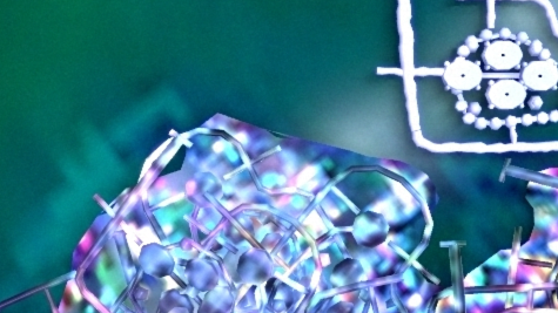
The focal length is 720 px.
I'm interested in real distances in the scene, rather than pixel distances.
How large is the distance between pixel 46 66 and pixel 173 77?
0.028m

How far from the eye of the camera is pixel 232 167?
157mm

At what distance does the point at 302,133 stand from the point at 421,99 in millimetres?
27

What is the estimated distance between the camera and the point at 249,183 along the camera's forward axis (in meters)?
0.156

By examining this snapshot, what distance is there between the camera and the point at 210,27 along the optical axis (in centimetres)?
15.7

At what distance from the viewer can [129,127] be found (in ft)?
0.528

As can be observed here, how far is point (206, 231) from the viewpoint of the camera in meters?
0.148

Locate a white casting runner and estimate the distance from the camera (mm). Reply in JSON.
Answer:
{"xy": [403, 4], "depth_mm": 151}

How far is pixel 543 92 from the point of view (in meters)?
0.153

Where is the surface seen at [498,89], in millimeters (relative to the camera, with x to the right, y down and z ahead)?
(47, -14, 151)

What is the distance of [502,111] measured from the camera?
154 millimetres

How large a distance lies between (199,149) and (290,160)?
0.79 inches

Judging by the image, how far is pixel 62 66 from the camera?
16.1cm

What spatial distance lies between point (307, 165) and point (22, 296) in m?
0.064

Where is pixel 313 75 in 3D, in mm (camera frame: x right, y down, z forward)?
(7, -18, 157)
